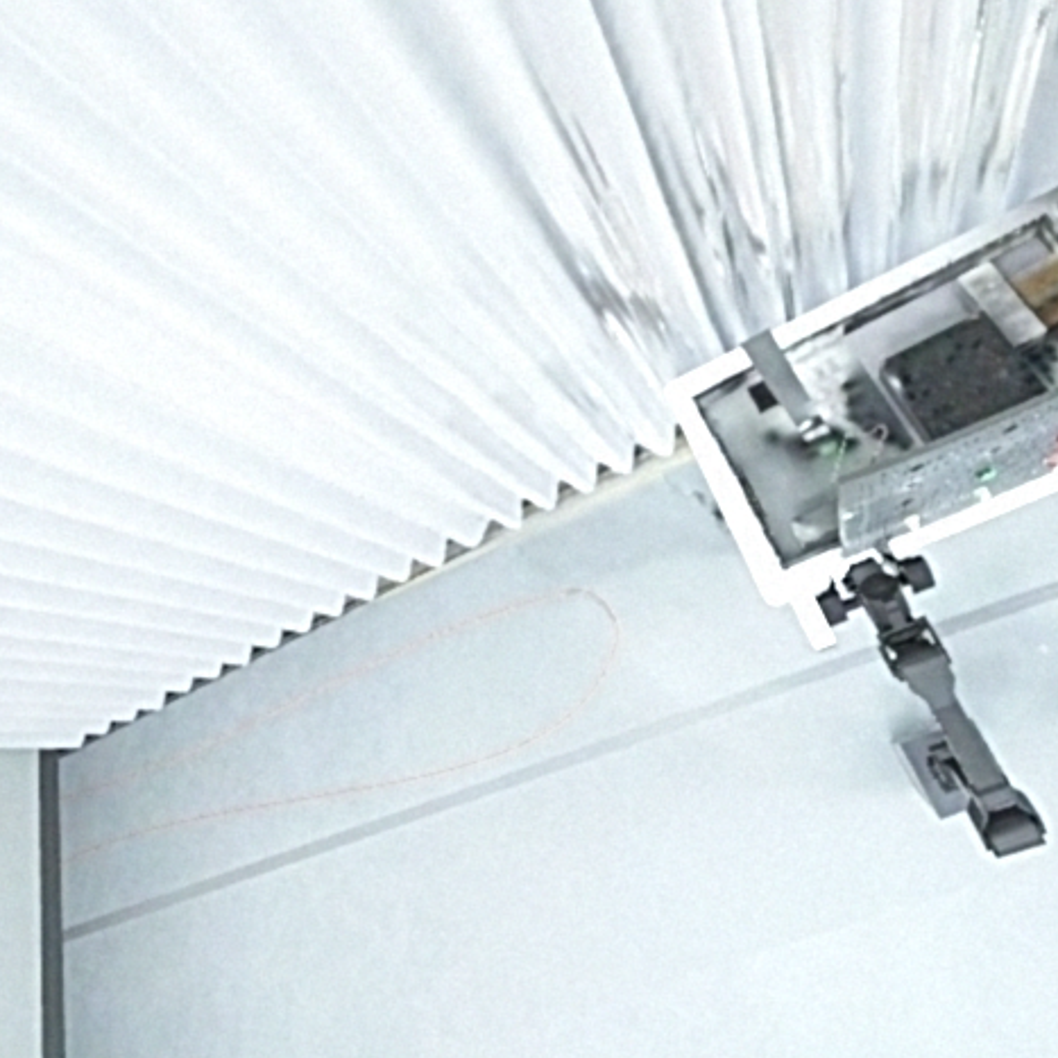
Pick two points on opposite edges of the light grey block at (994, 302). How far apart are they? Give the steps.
Actual size ≈ 20.7 cm
Opposite edges: (968, 271), (1031, 346)
Apparent size = sqrt((1031 - 968)^2 + (346 - 271)^2) = 98 px
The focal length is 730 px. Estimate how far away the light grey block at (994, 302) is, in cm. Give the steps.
Depth = focal length * actual size / apparent size = 730 * 20.7 / 98 = 154.2 cm
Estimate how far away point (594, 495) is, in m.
2.772
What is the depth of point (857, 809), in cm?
211.6
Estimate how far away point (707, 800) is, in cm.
228.3
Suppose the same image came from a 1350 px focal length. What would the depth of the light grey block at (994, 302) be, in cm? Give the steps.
Depth = focal length * actual size / apparent size = 1350 * 20.7 / 98 = 285.2 cm
